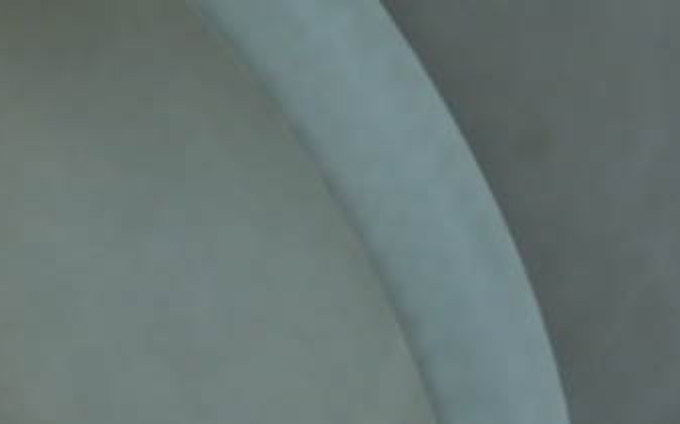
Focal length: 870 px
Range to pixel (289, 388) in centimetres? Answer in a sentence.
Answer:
From the viewpoint of this photo, pixel (289, 388) is 26.1 centimeters away.
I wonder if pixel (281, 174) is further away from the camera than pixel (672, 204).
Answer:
yep
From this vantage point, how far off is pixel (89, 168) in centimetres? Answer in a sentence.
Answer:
Judging by eye, pixel (89, 168) is 26.1 centimeters from the camera.
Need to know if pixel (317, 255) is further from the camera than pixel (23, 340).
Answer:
nope
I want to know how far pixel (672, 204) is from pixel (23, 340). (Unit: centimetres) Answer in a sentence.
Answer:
The 3D distance between pixel (672, 204) and pixel (23, 340) comes to 20.7 centimeters.
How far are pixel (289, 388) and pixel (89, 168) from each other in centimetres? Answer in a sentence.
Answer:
A straight line from pixel (289, 388) to pixel (89, 168) would be 8.5 centimeters long.
